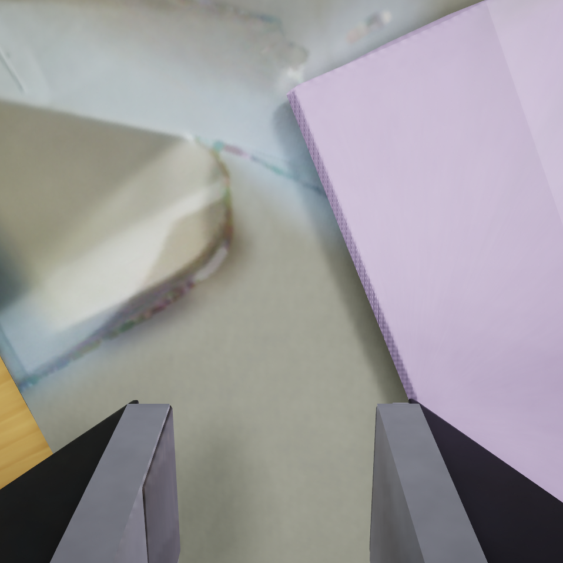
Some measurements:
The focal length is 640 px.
The point at (343, 0): more than 0.3 m from the lens or not? No.
Which is nearer to the camera, would you say: the point at (409, 321) or the point at (558, 51)? Use a full sentence. Of the two, the point at (409, 321) and the point at (558, 51), the one nearest the camera is the point at (558, 51).
Depth to the point at (560, 494), please. A rough figure will do. Use a full sentence. The distance between the lens and the point at (560, 494) is 0.14 m.
Does the gap between the lens and the point at (424, 40) exceed 0.28 m? No.
Please verify whether the lens is less than 0.08 m from the point at (422, 35). No.
Looking at this photo, what's the depth of the point at (442, 99)? A rough figure will do. Use a full sentence. The image puts the point at (442, 99) at a depth of 0.12 m.
